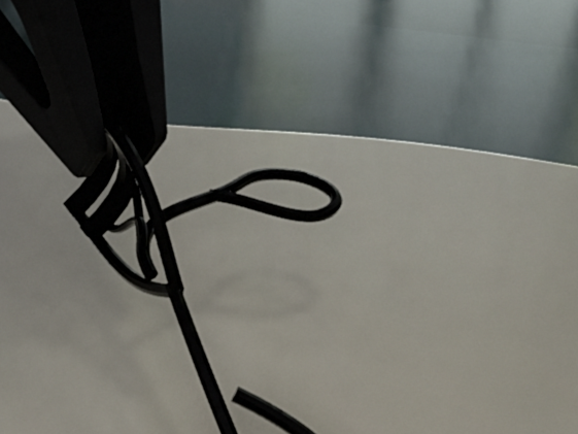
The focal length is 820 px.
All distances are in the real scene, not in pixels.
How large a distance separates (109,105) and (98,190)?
1.9 cm

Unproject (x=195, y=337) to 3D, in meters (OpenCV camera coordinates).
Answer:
(-0.017, 0.022, 0.148)

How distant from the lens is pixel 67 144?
0.168 metres

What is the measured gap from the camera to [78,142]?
0.539 ft

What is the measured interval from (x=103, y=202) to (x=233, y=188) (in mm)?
29

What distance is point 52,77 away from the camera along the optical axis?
163mm

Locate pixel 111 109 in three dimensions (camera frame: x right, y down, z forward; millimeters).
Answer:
(-40, -24, 183)

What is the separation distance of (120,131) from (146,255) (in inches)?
0.99

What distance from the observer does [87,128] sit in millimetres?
161

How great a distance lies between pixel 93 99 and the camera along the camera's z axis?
16.2 cm

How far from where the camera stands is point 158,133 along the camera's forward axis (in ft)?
0.556

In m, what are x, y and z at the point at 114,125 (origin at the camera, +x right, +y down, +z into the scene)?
(-0.035, -0.018, 0.163)

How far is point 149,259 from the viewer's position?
15.8 cm

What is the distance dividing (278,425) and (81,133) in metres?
0.068

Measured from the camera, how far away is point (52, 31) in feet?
0.517

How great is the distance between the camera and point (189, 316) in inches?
5.95

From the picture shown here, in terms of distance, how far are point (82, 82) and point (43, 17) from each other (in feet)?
0.047
